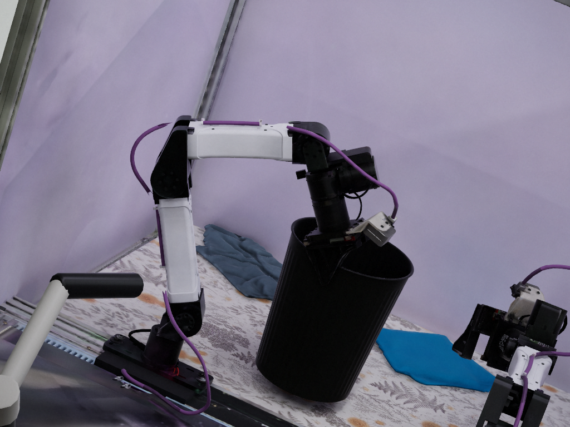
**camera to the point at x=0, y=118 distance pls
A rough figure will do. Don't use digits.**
nine feet

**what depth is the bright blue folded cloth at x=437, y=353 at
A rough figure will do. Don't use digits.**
twelve feet

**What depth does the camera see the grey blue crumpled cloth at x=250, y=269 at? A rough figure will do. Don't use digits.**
twelve feet

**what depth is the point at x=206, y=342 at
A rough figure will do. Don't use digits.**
eleven feet

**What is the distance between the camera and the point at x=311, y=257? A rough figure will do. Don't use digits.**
ten feet

